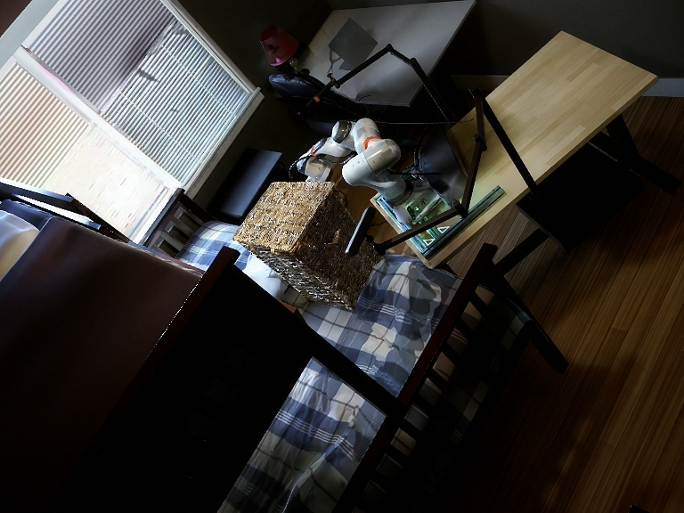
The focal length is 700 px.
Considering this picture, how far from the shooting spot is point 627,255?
3249 mm

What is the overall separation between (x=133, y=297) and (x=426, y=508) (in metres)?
1.355

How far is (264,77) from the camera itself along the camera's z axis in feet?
14.353

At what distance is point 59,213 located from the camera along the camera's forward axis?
115.62 inches

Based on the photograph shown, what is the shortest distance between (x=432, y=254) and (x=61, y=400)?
1530 mm

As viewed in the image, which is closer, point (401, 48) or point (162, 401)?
point (162, 401)

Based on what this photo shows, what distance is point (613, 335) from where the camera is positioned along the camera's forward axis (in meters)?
3.070

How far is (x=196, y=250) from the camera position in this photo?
3.980 meters

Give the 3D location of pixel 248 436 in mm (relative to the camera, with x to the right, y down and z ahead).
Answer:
(-262, 504, 1941)

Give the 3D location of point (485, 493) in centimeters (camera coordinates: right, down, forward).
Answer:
(61.9, 102.2, 299.3)

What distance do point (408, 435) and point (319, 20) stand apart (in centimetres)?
304.3

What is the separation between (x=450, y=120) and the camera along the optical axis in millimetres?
3236

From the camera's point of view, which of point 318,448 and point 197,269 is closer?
point 197,269

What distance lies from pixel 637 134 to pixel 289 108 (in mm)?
2128

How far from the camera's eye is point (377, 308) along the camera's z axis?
9.597 ft

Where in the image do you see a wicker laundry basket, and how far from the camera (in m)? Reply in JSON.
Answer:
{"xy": [307, 256], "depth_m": 2.750}

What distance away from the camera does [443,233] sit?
285.5cm

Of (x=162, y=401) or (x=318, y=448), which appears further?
(x=318, y=448)
